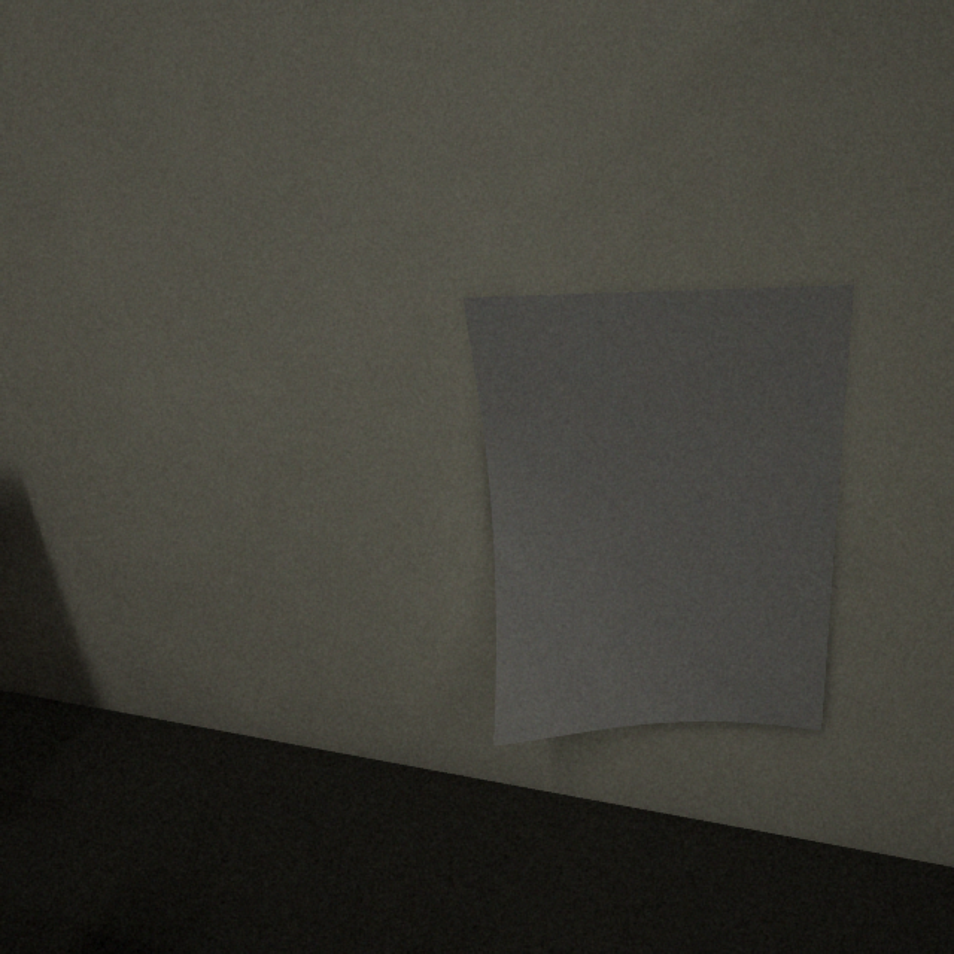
> Estimate the paper sheet at x=690, y=444's real width, not how big it looks in the image. Give it in centimetres.
I'd say 20.4 cm.
